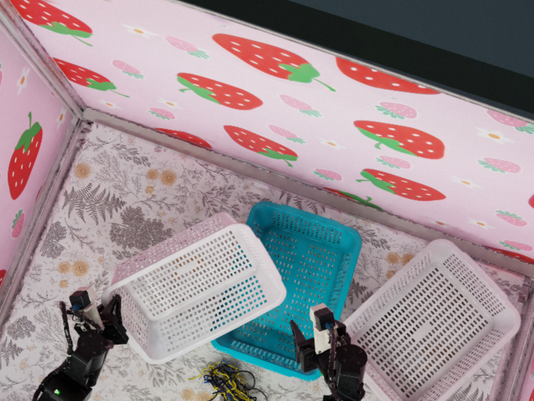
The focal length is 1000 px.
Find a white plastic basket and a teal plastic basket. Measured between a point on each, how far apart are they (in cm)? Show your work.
White plastic basket: at (156, 343), depth ≈ 223.6 cm
Teal plastic basket: at (349, 241), depth ≈ 230.9 cm
Offset in the image plane ≈ 49.1 cm
Depth offset = 230.9 - 223.6 = 7.3 cm
Total distance = √(offset in the image plane² + depth offset²) = √(49.1² + 7.3²) = 49.6 cm
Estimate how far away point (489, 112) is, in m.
1.484
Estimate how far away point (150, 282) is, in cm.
221.9
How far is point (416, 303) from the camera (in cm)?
231.6
